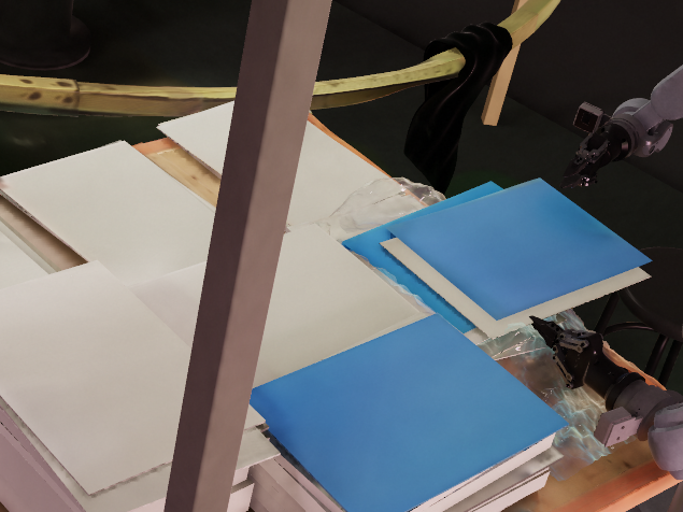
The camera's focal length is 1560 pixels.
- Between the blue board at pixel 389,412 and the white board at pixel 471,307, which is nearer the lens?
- The blue board is the nearer one.
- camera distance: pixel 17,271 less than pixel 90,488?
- No.
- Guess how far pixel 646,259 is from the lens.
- The camera is 8.1 feet from pixel 646,259.
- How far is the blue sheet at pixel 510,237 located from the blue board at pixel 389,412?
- Roughly 1.9 feet.
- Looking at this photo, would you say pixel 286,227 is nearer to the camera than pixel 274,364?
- No.
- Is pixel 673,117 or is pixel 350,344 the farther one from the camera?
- Looks like pixel 673,117.
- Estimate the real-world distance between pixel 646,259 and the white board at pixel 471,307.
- ~1.2 feet
